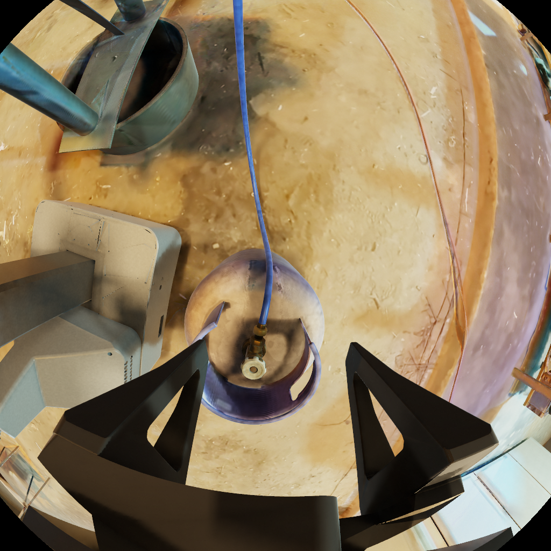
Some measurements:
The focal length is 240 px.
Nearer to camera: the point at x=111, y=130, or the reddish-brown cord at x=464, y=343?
The closer one is the point at x=111, y=130.
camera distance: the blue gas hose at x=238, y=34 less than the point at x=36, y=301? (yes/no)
Yes.
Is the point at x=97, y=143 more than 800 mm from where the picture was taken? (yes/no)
No.
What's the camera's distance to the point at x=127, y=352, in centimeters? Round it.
About 50 cm.
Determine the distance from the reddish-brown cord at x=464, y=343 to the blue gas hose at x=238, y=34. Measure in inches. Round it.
Estimated: 49 in.
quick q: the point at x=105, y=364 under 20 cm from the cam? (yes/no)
No.
